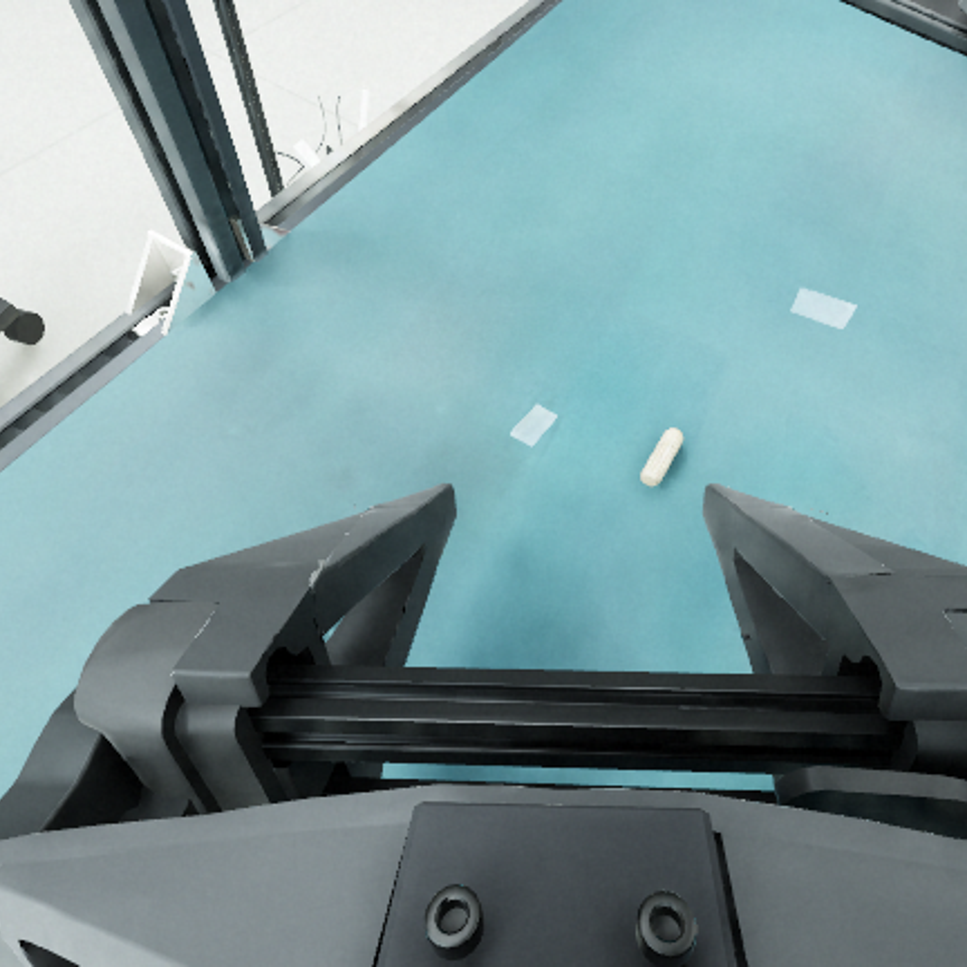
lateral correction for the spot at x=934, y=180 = Right.
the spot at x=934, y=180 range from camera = 341 mm.
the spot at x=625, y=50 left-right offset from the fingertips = 26 mm to the right.
